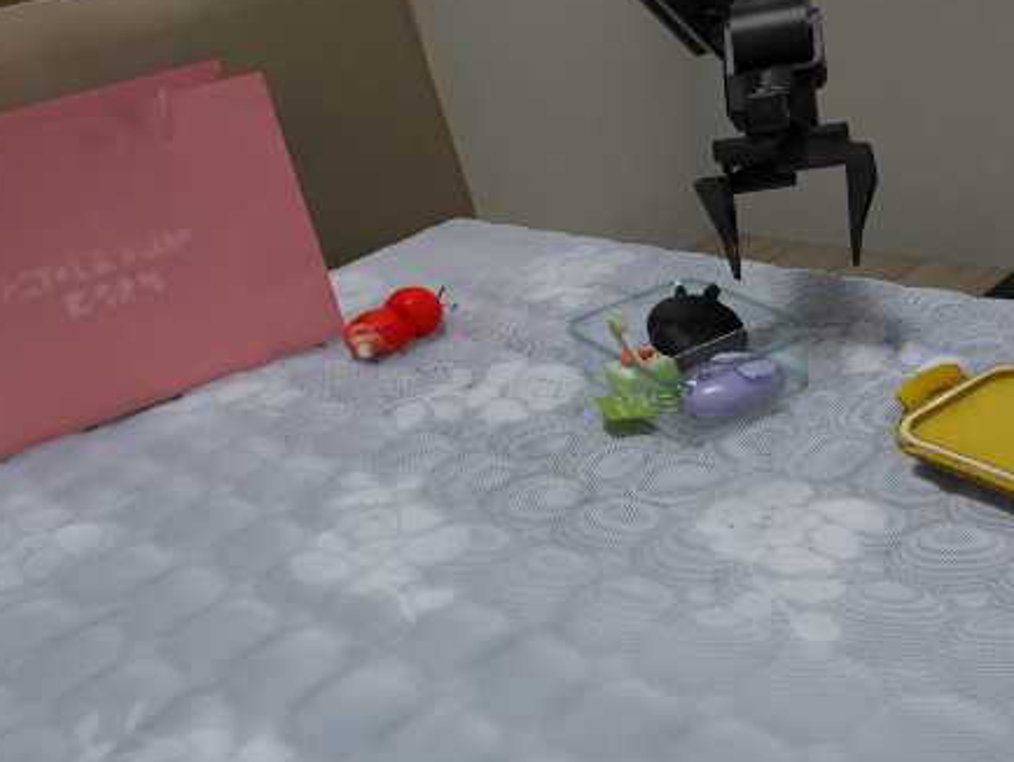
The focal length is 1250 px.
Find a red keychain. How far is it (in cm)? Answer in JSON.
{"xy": [424, 316], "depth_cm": 117.4}
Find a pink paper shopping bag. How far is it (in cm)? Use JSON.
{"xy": [122, 272], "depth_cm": 109.2}
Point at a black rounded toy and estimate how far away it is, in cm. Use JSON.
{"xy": [685, 328], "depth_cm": 99.5}
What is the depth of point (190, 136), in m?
1.098
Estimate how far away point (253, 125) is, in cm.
112.7
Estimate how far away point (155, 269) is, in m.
1.106
